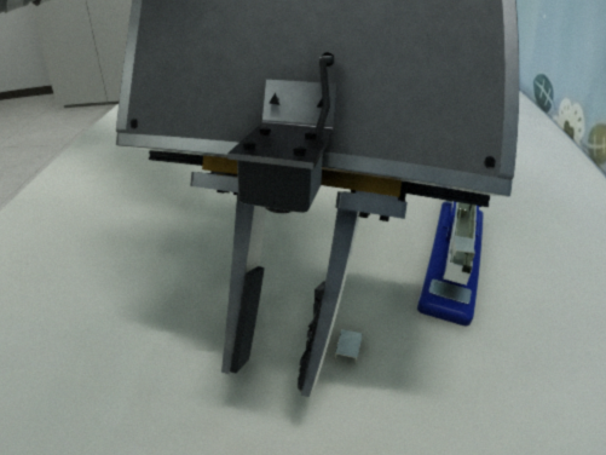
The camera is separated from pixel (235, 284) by 7.1 in.
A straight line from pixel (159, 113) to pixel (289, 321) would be 5.5 in long.
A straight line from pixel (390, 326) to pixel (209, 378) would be 4.2 in long.
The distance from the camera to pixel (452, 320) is 9.7 in.
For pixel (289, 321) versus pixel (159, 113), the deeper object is pixel (289, 321).
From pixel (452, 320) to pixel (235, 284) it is 5.5 in.
